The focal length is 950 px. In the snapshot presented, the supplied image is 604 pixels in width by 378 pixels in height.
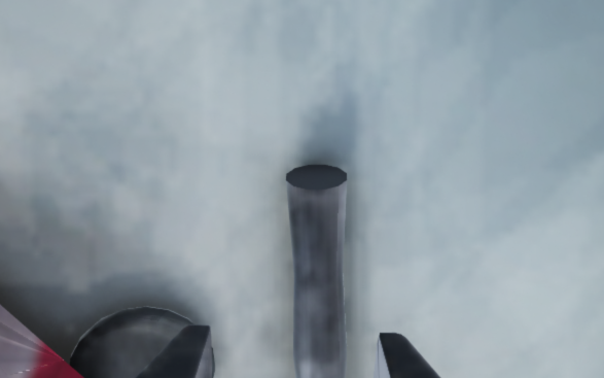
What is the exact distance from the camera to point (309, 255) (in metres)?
0.122

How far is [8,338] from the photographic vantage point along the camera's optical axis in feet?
0.410

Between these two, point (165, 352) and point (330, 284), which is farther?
point (330, 284)

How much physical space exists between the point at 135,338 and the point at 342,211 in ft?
0.117

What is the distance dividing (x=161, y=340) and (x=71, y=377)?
1.3cm

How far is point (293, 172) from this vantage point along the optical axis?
0.120 metres

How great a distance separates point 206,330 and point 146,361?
0.089ft

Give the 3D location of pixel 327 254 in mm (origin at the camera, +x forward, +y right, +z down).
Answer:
(122, 3, 9)

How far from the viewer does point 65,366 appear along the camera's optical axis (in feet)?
0.424

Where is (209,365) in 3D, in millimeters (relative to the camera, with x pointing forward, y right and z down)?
(113, -11, 21)

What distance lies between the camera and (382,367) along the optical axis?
107mm

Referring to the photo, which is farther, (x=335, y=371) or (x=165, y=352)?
(x=335, y=371)

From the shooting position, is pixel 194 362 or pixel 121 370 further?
pixel 121 370

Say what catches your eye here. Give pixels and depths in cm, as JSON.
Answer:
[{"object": "black screwdriver", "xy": [315, 235], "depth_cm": 12.0}]

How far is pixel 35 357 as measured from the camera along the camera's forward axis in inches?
4.98

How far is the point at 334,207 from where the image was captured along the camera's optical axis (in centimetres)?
11.8

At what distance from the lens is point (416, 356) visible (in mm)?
104
